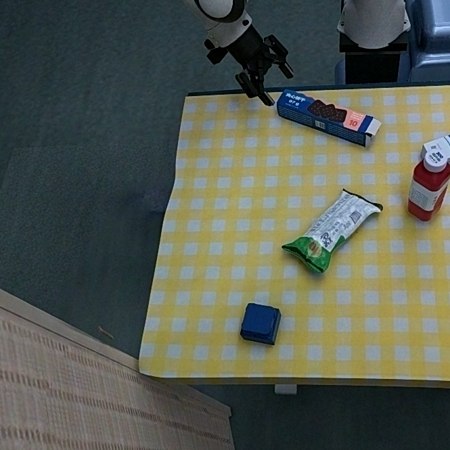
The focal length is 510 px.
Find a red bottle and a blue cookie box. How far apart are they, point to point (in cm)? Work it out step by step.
Red bottle: at (428, 185), depth ≈ 95.8 cm
Blue cookie box: at (297, 112), depth ≈ 119.8 cm
Gap in the image plane ≈ 31.0 cm
Depth gap = 119.8 − 95.8 = 24.0 cm
Straight-line distance = √(gap in the image plane² + depth gap²) = √(31.0² + 24.0²) = 39.2 cm
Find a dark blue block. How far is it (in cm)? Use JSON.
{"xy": [256, 315], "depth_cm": 96.5}
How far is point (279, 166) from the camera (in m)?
1.182
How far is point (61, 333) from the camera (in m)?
0.760
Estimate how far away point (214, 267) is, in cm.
108.4
